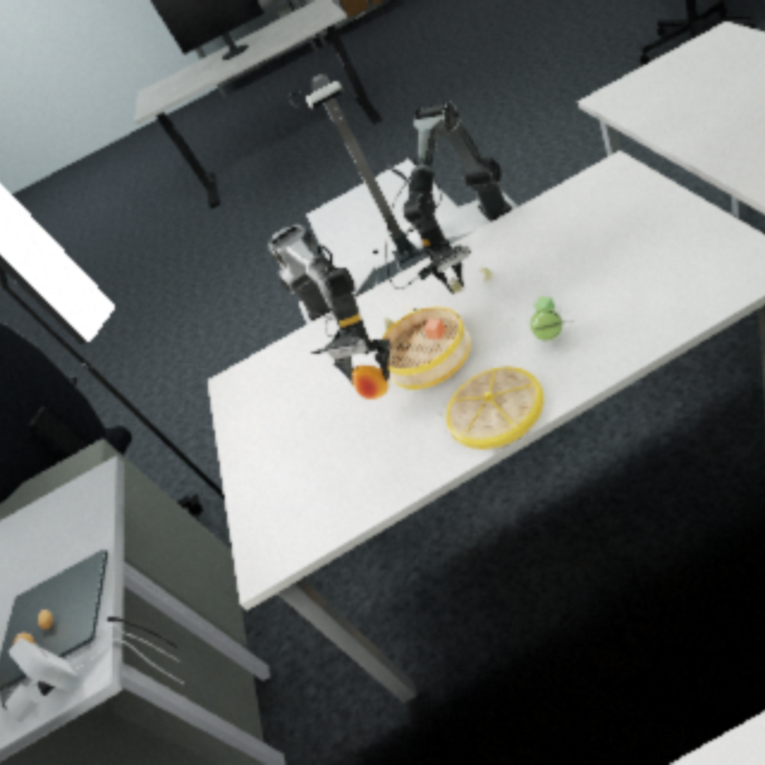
<question>How far apart are the bamboo steamer lid located at x=510, y=395 and the bamboo steamer located at x=429, y=369 in real space, point to point?</question>
<answer>0.22 meters.</answer>
<question>What would you say the width of the bamboo steamer lid located at x=510, y=395 is?</question>
<answer>0.22 meters.</answer>
<question>Depth estimate for the bamboo steamer lid located at x=510, y=395, please.</question>
<answer>1.45 meters.</answer>
